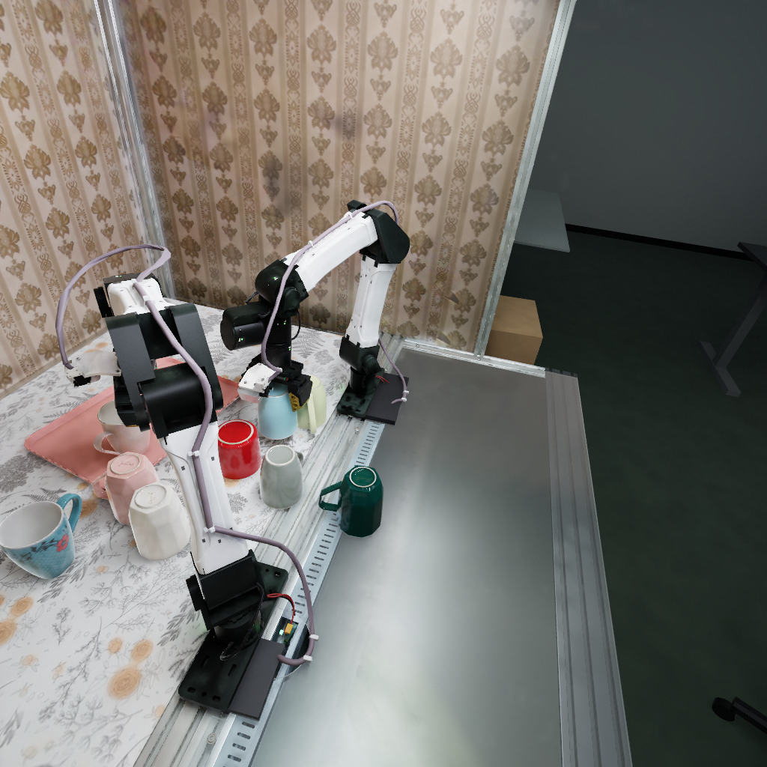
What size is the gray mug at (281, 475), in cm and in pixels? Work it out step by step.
True size ≈ 12.0 cm
Edge pixels: (281, 444), (281, 509)
Size in the image = 509 - 444 = 65 px
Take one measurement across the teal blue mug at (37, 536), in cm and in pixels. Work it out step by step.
True size ≈ 10.6 cm
Edge pixels: (32, 574), (43, 501)
Size in the image = √((43 - 32)² + (574 - 501)²) = 74 px
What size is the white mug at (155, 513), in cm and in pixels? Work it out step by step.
True size ≈ 12.8 cm
Edge pixels: (146, 485), (170, 557)
Size in the image = √((170 - 146)² + (557 - 485)²) = 76 px
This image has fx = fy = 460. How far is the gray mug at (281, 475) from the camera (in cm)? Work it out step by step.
Depth = focal length × true size / size in the image = 460 × 12.0 / 65 = 84.9 cm
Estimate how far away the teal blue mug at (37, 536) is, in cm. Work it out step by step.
Depth = focal length × true size / size in the image = 460 × 10.6 / 74 = 65.9 cm
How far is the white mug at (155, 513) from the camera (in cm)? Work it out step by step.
Depth = focal length × true size / size in the image = 460 × 12.8 / 76 = 77.5 cm
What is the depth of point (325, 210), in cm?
124.2
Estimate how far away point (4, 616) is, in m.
0.67
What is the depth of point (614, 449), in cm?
224.4
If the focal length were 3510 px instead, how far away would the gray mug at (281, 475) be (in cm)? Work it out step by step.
Depth = focal length × true size / size in the image = 3510 × 12.0 / 65 = 648.0 cm
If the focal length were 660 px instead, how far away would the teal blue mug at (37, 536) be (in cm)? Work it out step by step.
Depth = focal length × true size / size in the image = 660 × 10.6 / 74 = 94.5 cm
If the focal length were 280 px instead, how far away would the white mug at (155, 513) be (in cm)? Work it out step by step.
Depth = focal length × true size / size in the image = 280 × 12.8 / 76 = 47.2 cm
